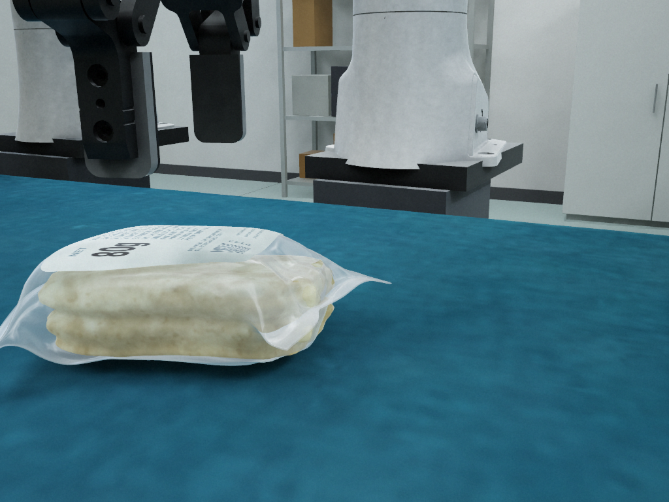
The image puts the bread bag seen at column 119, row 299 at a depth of 23 centimetres.
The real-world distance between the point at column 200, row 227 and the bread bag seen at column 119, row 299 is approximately 6 centimetres.
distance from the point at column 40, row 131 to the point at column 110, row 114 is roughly 74 centimetres
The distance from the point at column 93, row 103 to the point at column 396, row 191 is 45 centimetres.
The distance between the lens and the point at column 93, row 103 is 20 centimetres.
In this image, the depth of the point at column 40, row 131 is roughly 86 centimetres.
